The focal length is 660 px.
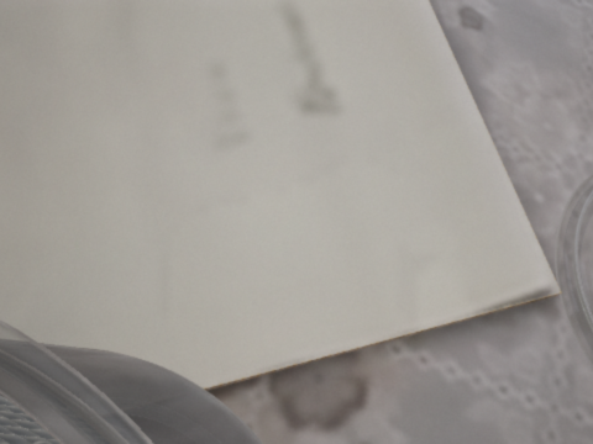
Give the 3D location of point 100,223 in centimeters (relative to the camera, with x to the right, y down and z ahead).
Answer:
(-7.4, 0.1, 25.1)

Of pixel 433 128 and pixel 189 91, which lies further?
pixel 433 128

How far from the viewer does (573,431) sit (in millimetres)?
263

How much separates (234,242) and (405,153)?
0.296 ft

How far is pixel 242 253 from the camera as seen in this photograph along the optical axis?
25.9cm

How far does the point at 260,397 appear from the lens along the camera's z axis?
24.3 cm

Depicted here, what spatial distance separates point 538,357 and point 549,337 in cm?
1.1

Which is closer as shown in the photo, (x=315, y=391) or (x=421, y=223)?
(x=315, y=391)

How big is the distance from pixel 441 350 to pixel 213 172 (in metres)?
0.118

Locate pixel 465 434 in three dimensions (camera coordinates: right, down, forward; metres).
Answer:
(0.065, 0.082, 0.253)

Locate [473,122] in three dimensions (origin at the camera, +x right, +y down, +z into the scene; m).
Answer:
(0.084, -0.047, 0.312)

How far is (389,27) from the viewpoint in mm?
326

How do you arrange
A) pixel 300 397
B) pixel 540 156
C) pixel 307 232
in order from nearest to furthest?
pixel 300 397 < pixel 307 232 < pixel 540 156

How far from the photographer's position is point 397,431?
9.78 inches

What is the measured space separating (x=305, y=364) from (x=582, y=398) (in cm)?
11.7

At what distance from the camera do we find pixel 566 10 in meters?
0.369

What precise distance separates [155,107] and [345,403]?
14.2cm

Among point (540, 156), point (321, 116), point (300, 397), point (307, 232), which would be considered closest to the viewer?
point (300, 397)

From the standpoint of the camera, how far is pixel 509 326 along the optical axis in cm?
27.7

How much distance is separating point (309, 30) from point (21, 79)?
129mm

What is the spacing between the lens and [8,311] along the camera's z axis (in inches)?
9.08

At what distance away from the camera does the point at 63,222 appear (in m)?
0.248
